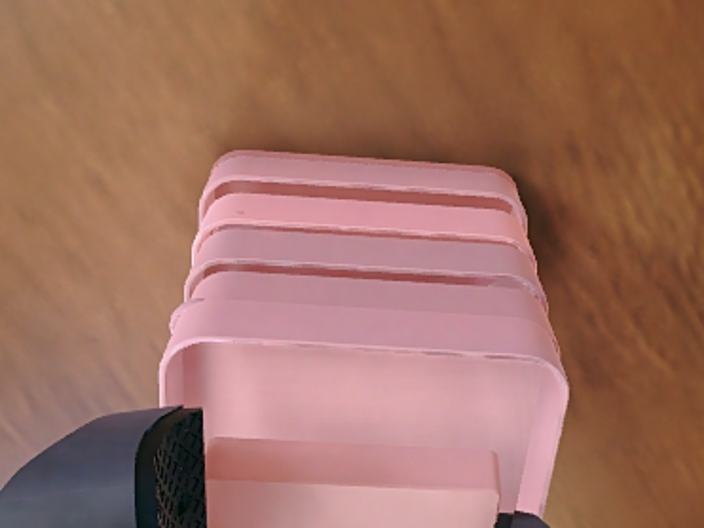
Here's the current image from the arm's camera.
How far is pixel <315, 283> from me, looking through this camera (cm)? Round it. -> about 18 cm
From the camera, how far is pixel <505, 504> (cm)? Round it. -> about 19 cm
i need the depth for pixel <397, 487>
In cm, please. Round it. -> about 16 cm
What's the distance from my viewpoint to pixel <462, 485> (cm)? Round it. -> about 16 cm
